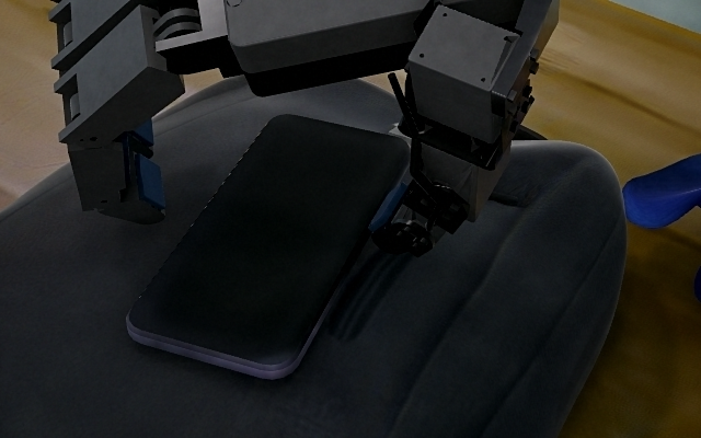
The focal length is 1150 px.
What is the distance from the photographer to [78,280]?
0.506 m

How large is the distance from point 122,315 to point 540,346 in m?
0.194

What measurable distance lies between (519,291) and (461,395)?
3.04 inches

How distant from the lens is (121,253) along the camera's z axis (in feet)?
1.697

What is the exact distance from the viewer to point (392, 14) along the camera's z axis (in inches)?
15.37

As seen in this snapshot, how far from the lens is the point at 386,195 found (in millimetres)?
531

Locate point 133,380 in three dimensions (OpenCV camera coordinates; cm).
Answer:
(-8.8, 6.6, 46.9)

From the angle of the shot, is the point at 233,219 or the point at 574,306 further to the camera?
the point at 574,306

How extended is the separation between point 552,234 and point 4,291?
0.276 meters

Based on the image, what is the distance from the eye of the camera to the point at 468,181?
16.36 inches

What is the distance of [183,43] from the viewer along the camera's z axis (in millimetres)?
399

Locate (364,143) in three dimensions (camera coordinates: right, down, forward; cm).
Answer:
(0.7, -3.6, 55.9)

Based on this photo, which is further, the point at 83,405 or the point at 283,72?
the point at 83,405

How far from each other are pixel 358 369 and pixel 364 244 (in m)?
0.064

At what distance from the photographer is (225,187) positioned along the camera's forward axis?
21.09 inches

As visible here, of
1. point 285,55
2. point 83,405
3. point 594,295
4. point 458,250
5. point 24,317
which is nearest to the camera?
point 285,55

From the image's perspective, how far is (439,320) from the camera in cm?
51.0
